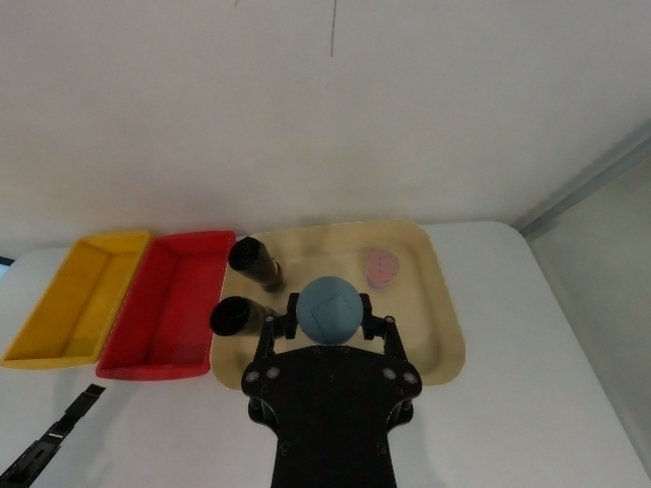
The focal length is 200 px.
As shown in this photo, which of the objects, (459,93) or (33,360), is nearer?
(459,93)

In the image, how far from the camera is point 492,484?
10.05 inches

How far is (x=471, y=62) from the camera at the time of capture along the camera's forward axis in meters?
0.190

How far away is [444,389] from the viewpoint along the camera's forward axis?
30.3cm

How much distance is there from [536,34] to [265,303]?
473mm

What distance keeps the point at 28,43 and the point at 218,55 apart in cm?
16.3

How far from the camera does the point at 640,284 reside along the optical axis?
0.823ft

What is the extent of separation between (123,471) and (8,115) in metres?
0.502

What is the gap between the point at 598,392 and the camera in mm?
282

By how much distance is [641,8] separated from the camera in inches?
6.31

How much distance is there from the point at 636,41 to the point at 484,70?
12.1 cm

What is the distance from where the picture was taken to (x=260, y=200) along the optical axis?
0.368 metres

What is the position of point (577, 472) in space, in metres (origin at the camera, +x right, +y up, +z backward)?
(0.316, -0.286, -0.252)

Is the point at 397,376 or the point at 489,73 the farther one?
the point at 489,73

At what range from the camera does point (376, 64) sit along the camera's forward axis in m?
0.191

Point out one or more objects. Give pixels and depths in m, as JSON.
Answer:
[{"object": "yellow plastic bin", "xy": [77, 306], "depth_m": 0.422}, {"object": "red plastic bin", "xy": [153, 342], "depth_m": 0.382}]

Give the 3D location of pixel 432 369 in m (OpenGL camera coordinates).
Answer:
(0.162, -0.190, -0.304)

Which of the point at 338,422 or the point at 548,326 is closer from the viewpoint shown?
the point at 338,422
